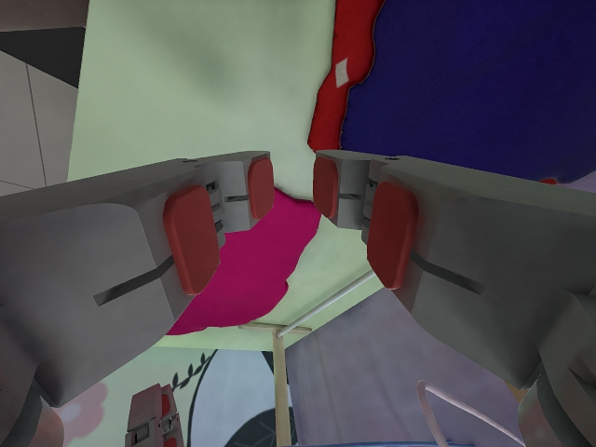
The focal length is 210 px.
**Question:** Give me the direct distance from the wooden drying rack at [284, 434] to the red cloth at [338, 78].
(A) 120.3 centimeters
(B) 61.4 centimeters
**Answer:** (B)

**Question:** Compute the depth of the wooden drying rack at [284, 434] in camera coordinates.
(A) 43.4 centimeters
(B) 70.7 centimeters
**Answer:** (A)

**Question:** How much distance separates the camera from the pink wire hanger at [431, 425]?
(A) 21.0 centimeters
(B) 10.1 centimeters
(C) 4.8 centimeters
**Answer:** (B)

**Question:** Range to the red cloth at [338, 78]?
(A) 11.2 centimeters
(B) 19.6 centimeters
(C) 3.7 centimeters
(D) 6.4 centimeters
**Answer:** (B)

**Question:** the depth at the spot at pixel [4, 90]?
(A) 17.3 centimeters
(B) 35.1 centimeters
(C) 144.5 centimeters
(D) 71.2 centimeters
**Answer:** (D)

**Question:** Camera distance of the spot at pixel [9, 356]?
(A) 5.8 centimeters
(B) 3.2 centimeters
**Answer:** (B)

